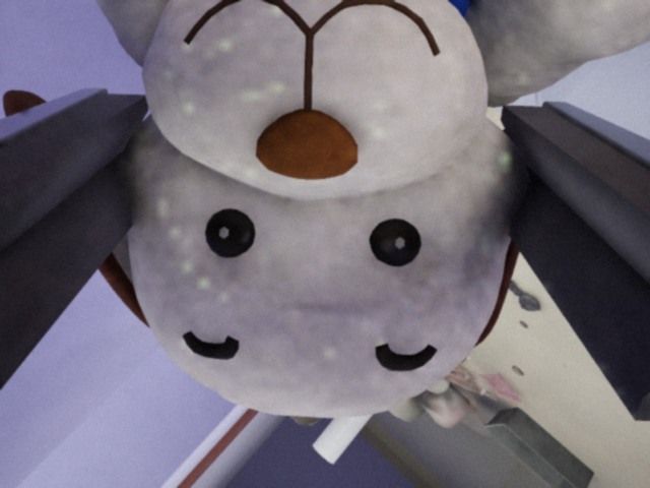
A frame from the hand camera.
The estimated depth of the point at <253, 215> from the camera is 8.8 cm.
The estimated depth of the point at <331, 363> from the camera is 8.9 cm.
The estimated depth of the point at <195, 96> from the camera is 6.3 cm.
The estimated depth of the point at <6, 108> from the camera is 10.9 cm.
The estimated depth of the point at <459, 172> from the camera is 8.8 cm.
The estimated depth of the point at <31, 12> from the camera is 32.1 cm.
